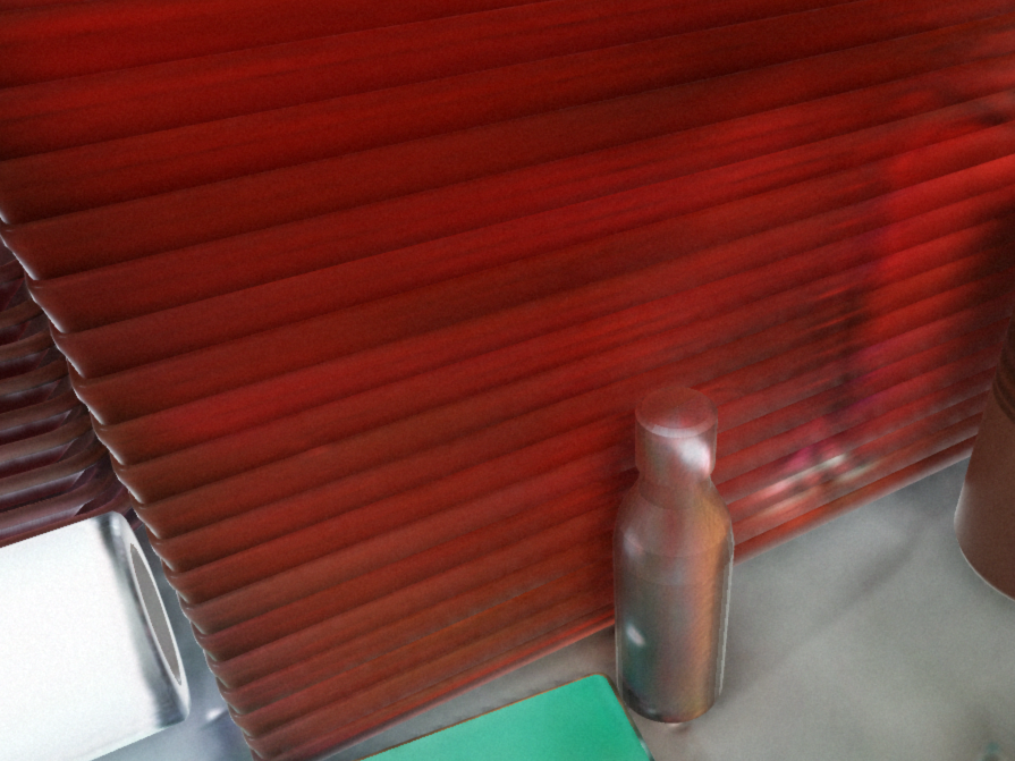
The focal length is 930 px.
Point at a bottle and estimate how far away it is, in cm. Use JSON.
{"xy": [671, 619], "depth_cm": 24.7}
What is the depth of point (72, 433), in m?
0.279
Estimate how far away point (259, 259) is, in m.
0.173
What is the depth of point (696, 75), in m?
0.201
